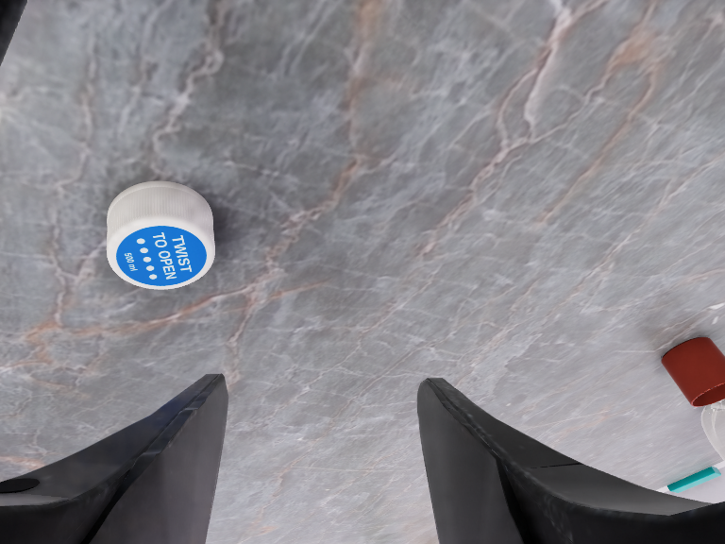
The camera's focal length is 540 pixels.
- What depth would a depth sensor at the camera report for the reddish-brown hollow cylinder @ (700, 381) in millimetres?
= 314
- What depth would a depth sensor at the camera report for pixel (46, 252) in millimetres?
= 157
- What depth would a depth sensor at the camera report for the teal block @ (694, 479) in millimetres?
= 606
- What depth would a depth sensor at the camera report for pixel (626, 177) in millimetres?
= 202
